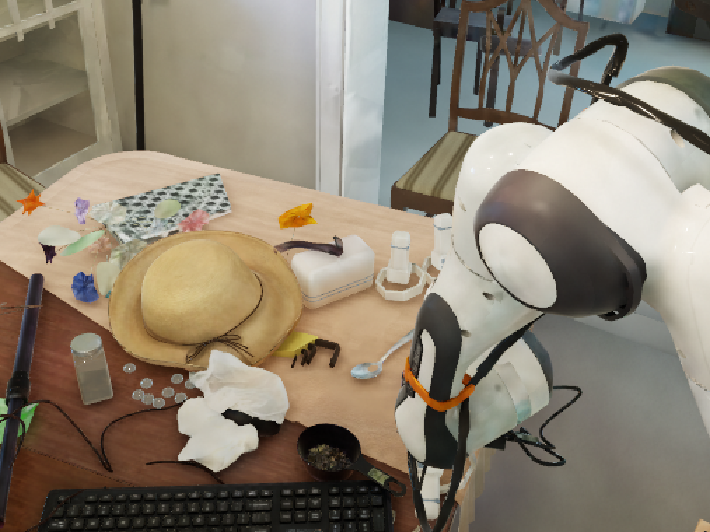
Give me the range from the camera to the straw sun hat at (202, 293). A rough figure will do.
129 centimetres.

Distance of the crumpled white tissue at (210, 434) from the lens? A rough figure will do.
120 centimetres.

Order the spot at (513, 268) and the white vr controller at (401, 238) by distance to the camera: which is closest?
The spot at (513, 268).

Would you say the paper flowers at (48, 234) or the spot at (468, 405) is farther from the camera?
The paper flowers at (48, 234).

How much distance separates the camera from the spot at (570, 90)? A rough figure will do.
254 centimetres.

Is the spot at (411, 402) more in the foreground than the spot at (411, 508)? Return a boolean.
True

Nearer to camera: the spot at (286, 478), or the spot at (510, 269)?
The spot at (510, 269).

